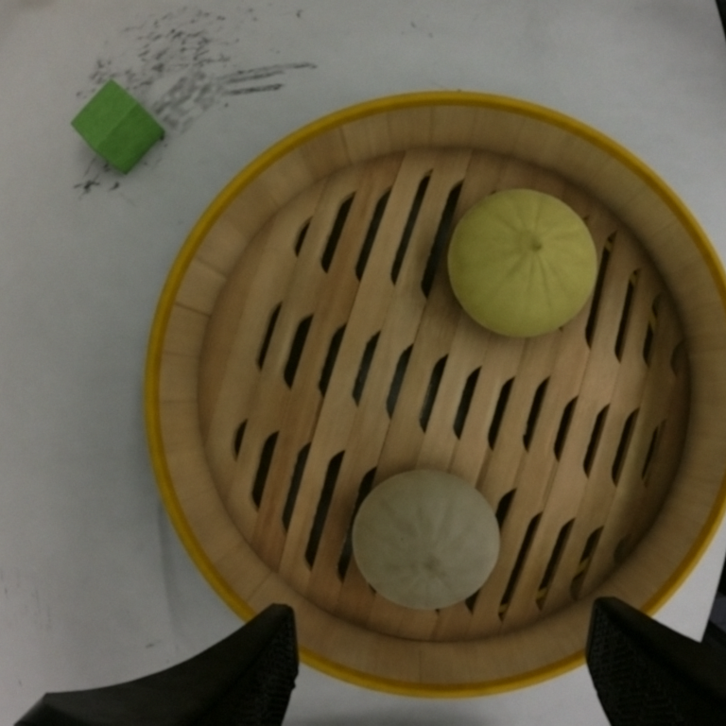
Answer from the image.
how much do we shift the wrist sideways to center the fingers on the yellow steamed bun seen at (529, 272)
I'd say 2.9 cm to the right.
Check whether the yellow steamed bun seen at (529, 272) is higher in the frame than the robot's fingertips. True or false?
True.
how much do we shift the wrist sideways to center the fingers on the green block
I'd say 16.0 cm to the left.
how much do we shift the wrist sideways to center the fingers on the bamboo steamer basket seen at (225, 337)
I'd say 8.6 cm to the left.
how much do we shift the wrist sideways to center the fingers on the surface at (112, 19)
I'd say 22.6 cm to the left.
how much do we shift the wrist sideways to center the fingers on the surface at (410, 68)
I'd say 1.2 cm to the left.
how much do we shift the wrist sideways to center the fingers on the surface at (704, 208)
I'd say 14.6 cm to the right.
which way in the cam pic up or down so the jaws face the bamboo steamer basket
Up.
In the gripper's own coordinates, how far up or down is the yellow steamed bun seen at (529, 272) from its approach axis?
It's 9.5 cm up in the gripper's frame.
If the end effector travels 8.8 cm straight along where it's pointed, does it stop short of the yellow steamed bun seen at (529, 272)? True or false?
False.
